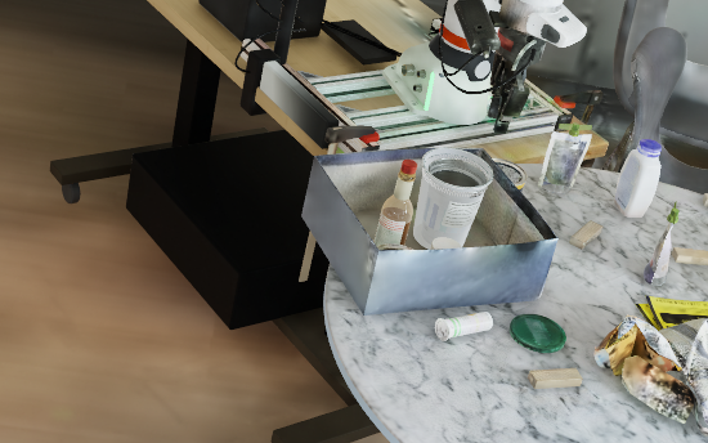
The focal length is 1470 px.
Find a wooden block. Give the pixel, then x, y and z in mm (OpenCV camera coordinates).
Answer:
[547, 381], at (278, 230, 2105)

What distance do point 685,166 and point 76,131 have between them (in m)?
1.588

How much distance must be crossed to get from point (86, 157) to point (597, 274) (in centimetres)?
163.4

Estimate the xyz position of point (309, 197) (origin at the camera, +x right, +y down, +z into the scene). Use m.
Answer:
(-0.071, -0.038, 2.336)

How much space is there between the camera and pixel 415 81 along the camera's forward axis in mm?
2750

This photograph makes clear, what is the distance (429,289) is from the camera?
2.194 metres

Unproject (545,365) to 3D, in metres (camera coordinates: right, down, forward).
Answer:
(0.282, 0.212, 2.161)

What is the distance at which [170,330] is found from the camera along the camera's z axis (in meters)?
3.273

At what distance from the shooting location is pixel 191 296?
339.2cm

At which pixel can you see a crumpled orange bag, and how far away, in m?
(621, 347), 2.131 m

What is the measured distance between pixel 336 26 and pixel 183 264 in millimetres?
676

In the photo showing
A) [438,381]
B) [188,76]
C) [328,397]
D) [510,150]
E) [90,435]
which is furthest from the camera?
[188,76]

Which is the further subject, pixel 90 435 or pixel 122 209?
pixel 122 209

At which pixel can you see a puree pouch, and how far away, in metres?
[657,274], 2.390 metres

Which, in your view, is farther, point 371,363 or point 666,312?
point 666,312

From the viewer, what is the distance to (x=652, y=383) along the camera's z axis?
2.123 metres

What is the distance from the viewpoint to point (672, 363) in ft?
6.957

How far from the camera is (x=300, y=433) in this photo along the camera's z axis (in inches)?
114.55

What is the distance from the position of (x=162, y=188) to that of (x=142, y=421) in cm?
56.4

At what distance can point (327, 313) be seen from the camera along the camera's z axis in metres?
2.165

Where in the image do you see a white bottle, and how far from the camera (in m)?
[635,188], 2.534 m
